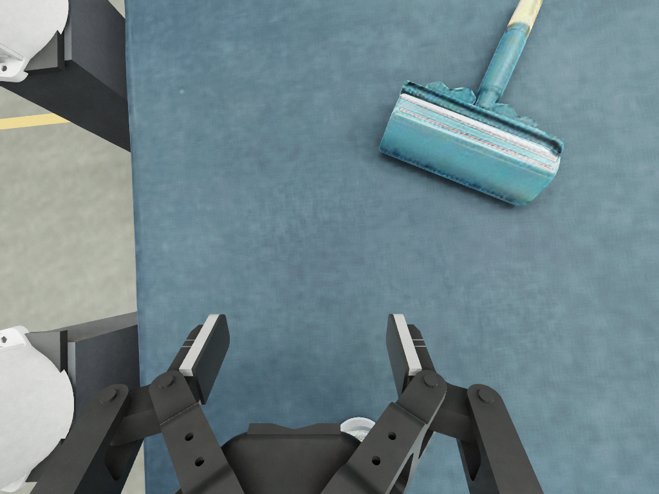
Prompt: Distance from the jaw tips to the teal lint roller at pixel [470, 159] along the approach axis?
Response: About 17.3 centimetres

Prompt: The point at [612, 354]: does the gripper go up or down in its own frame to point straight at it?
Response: Down

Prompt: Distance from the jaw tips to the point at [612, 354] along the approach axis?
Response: About 10.2 centimetres

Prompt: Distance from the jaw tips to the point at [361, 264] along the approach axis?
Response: About 16.5 centimetres

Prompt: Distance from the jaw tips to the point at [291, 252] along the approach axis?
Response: About 17.7 centimetres

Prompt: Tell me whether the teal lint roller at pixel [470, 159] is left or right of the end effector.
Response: Right

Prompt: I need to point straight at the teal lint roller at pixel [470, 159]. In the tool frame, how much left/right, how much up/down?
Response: Right 15.2 centimetres / up 5.6 centimetres

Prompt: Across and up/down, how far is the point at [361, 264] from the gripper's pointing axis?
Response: Right 4.9 centimetres / down 5.9 centimetres

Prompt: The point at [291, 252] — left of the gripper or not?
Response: Yep

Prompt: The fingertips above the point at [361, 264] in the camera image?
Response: Nope

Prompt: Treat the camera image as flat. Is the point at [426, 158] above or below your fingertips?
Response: Above

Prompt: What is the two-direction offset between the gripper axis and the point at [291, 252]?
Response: Left 3.3 centimetres / down 5.0 centimetres

